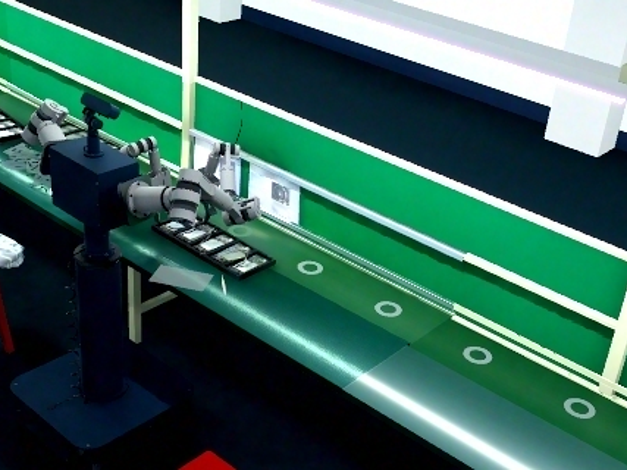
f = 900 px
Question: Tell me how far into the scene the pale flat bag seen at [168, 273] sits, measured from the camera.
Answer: 3.32 m

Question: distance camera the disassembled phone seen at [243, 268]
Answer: 3.37 m

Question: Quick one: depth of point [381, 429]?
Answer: 3.76 m

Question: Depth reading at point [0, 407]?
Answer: 3.71 m

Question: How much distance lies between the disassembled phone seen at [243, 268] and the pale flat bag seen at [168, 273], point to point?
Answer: 0.27 m

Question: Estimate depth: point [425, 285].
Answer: 3.31 m

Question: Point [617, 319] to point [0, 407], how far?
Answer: 2.44 m

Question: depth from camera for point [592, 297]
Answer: 2.85 m

